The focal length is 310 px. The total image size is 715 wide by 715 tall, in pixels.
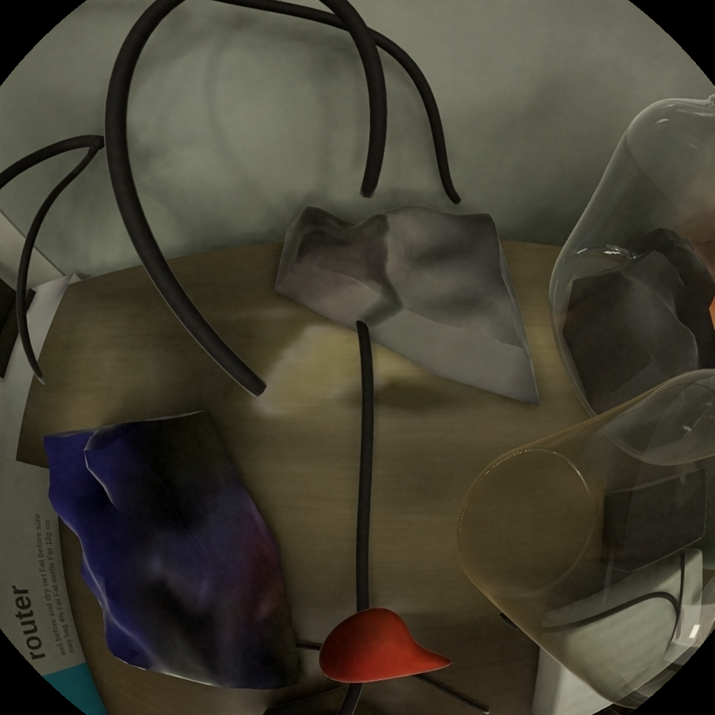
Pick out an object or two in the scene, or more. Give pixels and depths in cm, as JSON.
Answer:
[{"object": "dark blue bag", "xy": [193, 532], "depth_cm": 9.6}]

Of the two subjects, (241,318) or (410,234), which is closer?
(410,234)

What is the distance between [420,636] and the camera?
0.350ft

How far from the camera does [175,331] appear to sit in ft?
0.62

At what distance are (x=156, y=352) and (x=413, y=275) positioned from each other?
0.17 metres

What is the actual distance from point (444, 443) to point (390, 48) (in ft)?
0.65

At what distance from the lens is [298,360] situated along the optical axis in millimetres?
172

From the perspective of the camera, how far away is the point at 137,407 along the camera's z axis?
16.8cm

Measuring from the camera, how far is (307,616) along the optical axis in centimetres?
11.5

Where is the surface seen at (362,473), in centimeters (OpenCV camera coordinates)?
(0.2, 5.5, 13.9)

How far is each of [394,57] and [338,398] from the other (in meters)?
0.18

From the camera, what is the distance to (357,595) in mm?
113

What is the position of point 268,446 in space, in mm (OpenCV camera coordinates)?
(-47, 47, 154)

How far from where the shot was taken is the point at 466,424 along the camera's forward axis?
151 millimetres

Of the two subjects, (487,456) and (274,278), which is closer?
(487,456)

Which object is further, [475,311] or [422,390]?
[422,390]

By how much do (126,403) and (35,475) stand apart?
0.11 meters

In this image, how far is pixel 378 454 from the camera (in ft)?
0.49
